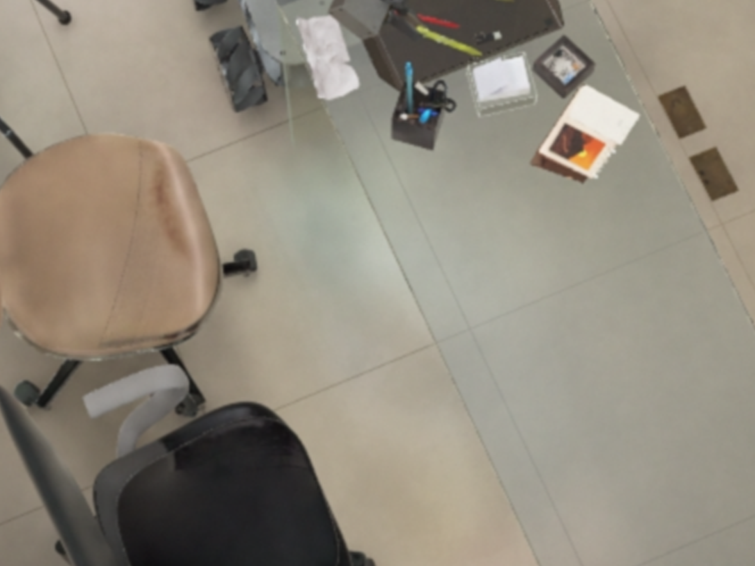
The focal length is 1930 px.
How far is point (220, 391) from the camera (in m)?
4.149
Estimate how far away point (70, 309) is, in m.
3.686
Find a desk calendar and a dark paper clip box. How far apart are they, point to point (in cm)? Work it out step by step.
Desk calendar: pixel (602, 116), depth ≈ 345.4 cm
Dark paper clip box: pixel (588, 66), depth ≈ 348.7 cm
Difference in the image plane ≈ 9.5 cm
Depth difference = 348.7 - 345.4 = 3.3 cm
Total distance = sqrt(difference in the image plane^2 + depth difference^2) = sqrt(9.5^2 + 3.3^2) = 10.1 cm
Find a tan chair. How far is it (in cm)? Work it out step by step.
Location: (56, 238)
Edges: (84, 360), (102, 132)
Apparent span = sqrt((102 - 84)^2 + (360 - 132)^2) = 229 px
Physical span ≈ 45.9 cm
Depth = focal length * physical span / apparent span = 1930 * 45.9 / 229 = 386.8 cm
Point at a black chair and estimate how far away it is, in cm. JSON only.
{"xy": [245, 502], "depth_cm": 353.8}
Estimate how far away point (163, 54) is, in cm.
439.3
